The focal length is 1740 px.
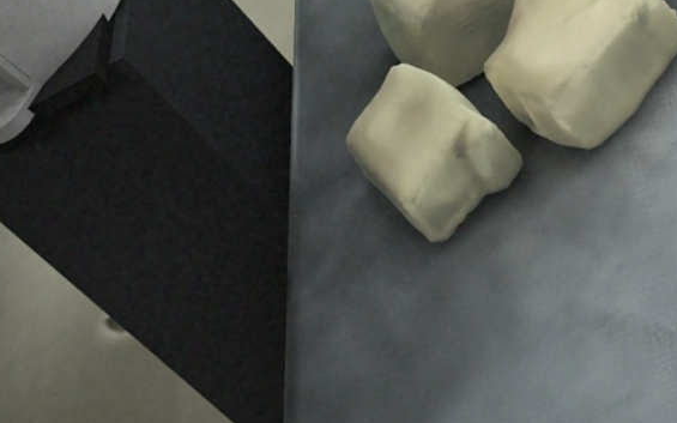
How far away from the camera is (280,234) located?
3.373ft

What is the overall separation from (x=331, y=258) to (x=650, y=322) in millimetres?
165

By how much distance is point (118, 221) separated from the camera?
1020 millimetres

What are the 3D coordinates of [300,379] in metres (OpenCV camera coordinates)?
(-0.015, 0.066, 0.689)

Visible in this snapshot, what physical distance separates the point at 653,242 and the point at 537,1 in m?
0.118

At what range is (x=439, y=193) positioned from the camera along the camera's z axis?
0.678m

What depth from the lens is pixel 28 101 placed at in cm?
93.6

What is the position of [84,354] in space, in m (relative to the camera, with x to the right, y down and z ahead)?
(-0.330, 0.185, 2.264)

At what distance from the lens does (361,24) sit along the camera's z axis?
0.814 m

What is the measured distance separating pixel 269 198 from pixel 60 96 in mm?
147

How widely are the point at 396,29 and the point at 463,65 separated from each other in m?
0.035

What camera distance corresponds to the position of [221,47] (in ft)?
3.407

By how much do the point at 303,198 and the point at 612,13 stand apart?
0.170m

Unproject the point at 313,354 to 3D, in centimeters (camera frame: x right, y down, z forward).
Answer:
(-1.0, 5.7, 69.4)

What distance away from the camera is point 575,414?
59.7 cm

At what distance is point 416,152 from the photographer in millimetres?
679

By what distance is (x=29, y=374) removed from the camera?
2.308 metres

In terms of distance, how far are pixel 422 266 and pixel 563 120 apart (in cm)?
8.2
